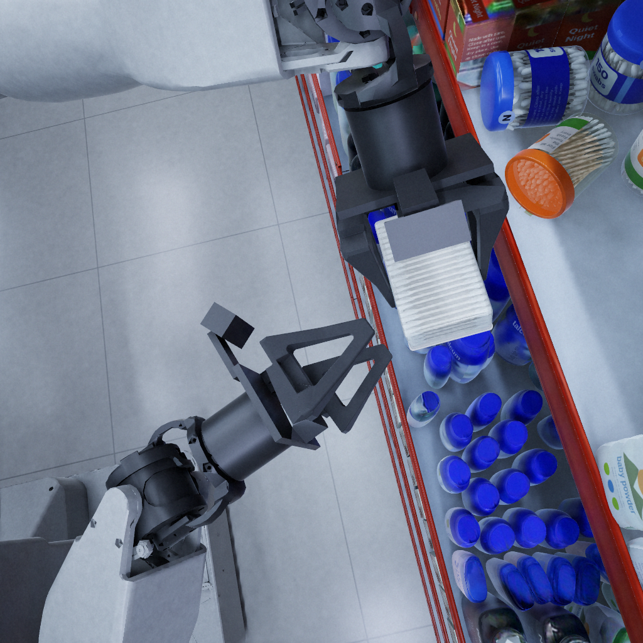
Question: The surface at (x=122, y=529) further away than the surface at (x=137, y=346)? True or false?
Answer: false

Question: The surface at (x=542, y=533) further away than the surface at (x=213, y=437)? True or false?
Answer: true

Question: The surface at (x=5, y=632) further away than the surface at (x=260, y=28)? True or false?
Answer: true

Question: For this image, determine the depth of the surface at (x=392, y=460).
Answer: About 141 cm.

